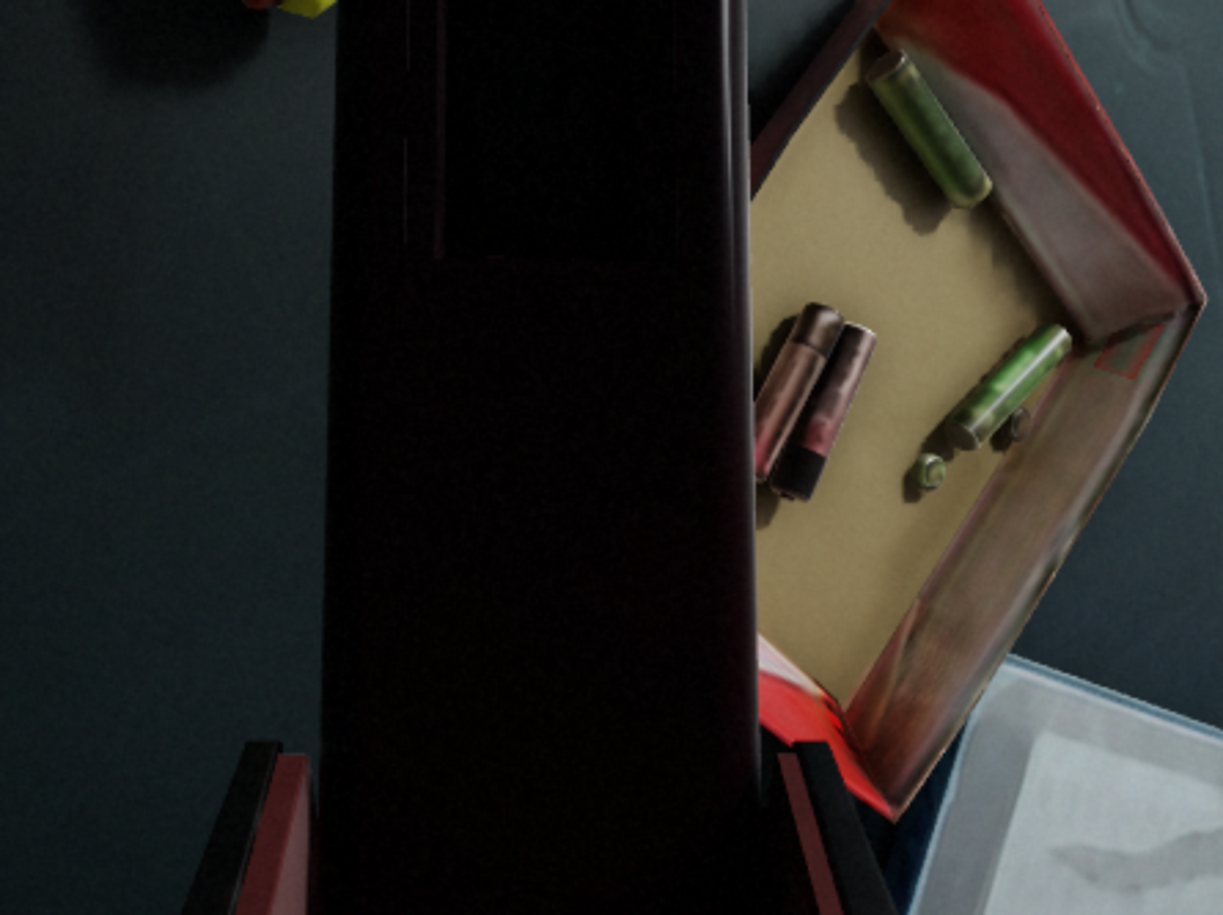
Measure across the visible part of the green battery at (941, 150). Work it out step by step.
Physical span: about 4.4 cm
Edges: (880, 57), (976, 203)
Span in pixels = sqrt((976 - 880)^2 + (203 - 57)^2) = 175 px
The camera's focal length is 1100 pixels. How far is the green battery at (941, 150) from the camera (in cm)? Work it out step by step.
Depth = focal length * physical span / span in pixels = 1100 * 4.4 / 175 = 27.7 cm
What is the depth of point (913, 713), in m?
0.28
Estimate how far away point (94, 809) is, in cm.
20.4
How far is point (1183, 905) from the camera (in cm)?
34.7
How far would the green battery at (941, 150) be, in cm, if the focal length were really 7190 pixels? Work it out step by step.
Depth = focal length * physical span / span in pixels = 7190 * 4.4 / 175 = 180.8 cm
